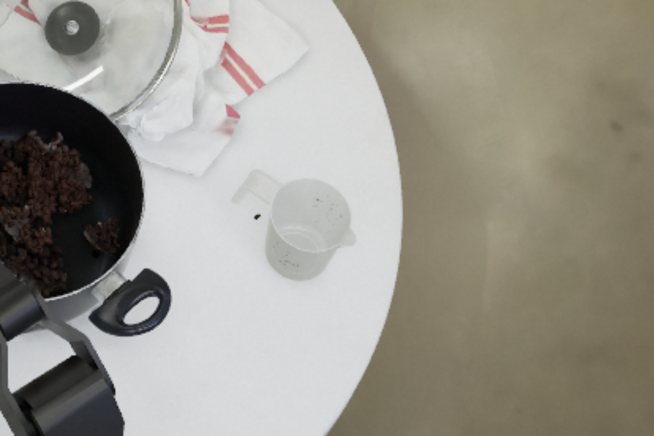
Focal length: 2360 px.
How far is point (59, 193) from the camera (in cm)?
242.1
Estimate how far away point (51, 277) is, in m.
2.38
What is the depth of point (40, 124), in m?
2.44
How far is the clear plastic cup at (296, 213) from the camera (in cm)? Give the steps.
True size ≈ 10.3 cm
Opposite edges: (275, 178), (328, 265)
Size in pixels = sqrt((328 - 275)^2 + (265 - 178)^2) = 102 px
Distance from the camera = focal length * true size / size in pixels = 2360 * 10.3 / 102 = 238.3 cm
